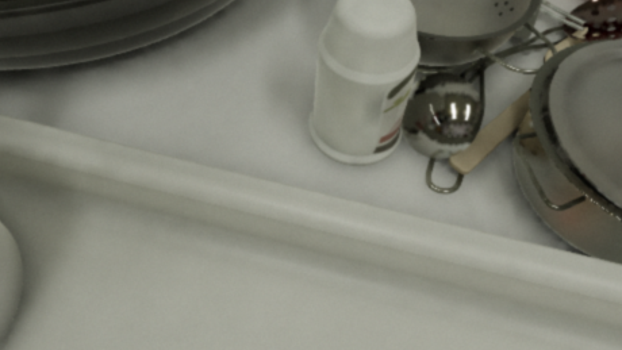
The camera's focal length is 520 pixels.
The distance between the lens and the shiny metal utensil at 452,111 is 21.1 centimeters.
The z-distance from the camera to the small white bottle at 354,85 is 18.4 centimeters.
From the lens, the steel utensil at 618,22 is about 26.8 centimeters away.
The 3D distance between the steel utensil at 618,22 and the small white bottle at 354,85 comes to 17.9 centimeters.
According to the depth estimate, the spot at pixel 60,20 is 19.6 centimeters from the camera.
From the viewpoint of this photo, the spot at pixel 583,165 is 17.9 centimeters away.
